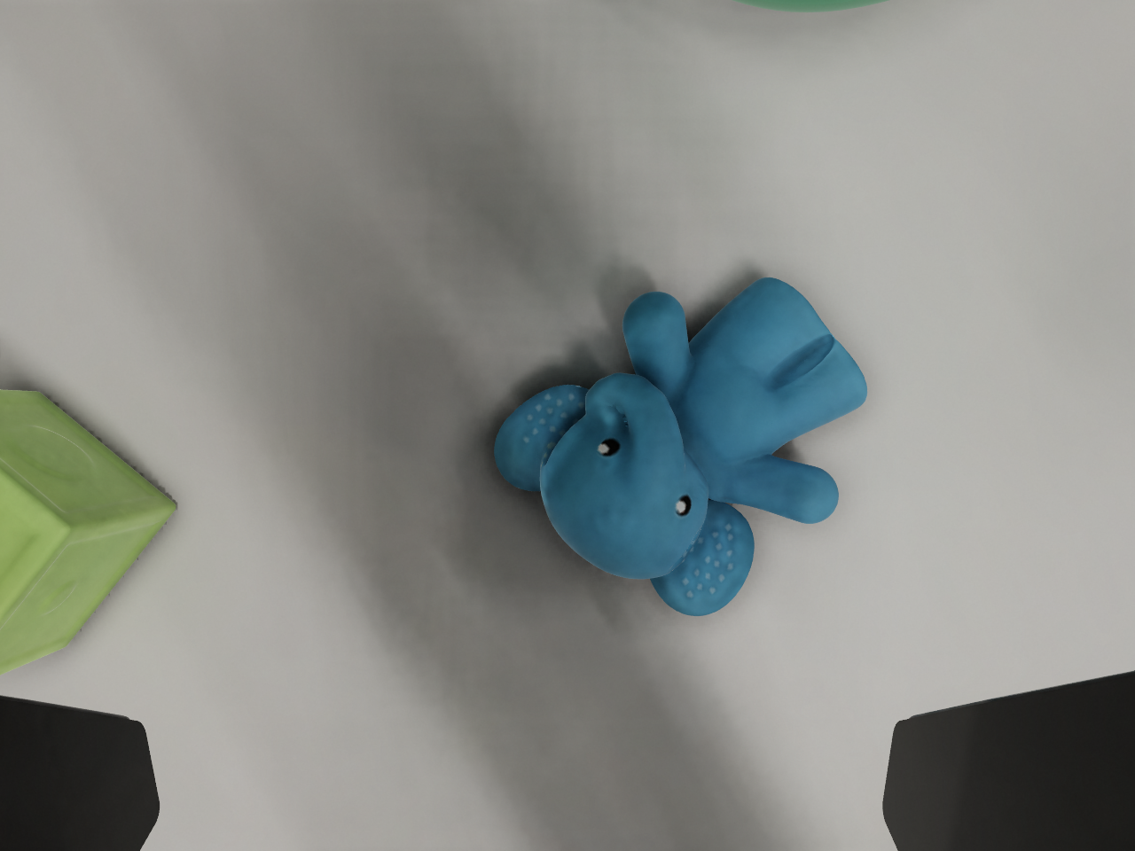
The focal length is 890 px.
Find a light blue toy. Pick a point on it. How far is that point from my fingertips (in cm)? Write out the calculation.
Where the fingertips would meet: at (520, 762), depth ≈ 9.0 cm
Light blue toy: at (608, 459), depth ≈ 22.1 cm
Forward = object depth - fingertip depth = 22.1 - 9.0 = 13.1 cm
Right of the fingertips ≈ 1.5 cm
Down from the fingertips ≈ -2.5 cm
Distance = √(forward² + right² + down²) = √(13.1² + 1.5² + (-2.5)²) = 13.4 cm
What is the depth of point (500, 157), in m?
0.256
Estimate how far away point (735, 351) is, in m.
0.229
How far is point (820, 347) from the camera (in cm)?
23.0
